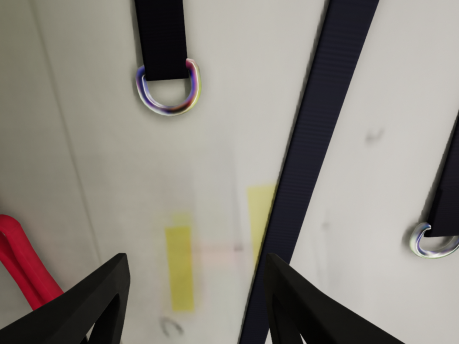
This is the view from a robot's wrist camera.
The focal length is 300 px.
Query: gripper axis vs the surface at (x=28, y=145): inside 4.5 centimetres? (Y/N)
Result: N
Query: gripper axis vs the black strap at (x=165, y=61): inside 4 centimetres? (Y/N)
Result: N
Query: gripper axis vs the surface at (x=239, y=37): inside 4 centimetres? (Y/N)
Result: N
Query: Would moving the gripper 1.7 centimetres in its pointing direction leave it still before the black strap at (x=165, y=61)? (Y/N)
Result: Y
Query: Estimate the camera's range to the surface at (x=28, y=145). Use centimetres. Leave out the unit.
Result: 13.1
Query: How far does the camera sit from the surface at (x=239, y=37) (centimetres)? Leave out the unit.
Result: 10.9
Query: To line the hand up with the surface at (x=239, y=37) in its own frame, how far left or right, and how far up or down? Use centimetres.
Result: right by 1.6 / up by 7.5
